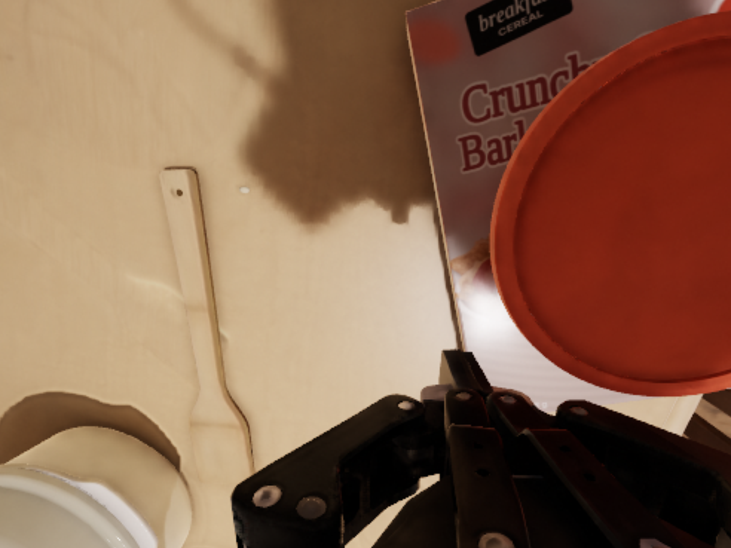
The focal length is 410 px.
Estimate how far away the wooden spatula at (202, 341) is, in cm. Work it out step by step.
True size ≈ 29.7 cm
Opposite edges: (169, 171), (230, 485)
Size in pixels = √((230 − 169)² + (485 − 171)²) = 320 px
Depth = focal length × true size / size in pixels = 410 × 29.7 / 320 = 38.1 cm
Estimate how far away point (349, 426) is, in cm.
10.8
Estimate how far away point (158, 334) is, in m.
0.38
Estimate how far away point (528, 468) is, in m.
0.10
